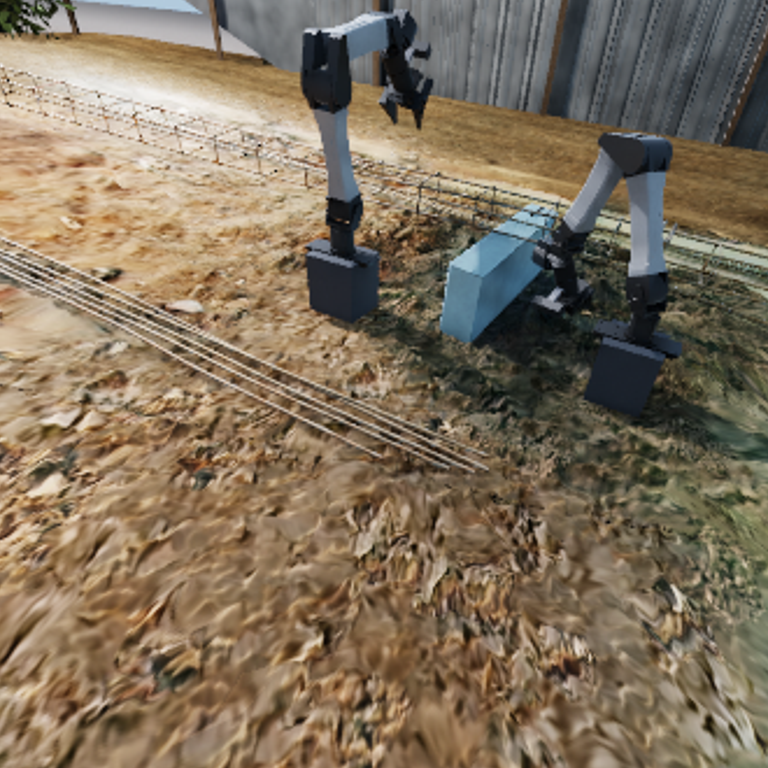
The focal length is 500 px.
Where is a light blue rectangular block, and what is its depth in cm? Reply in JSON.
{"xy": [473, 287], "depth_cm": 126.0}
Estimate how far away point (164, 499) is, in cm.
85.3
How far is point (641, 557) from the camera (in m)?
0.887
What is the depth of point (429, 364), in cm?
122.2
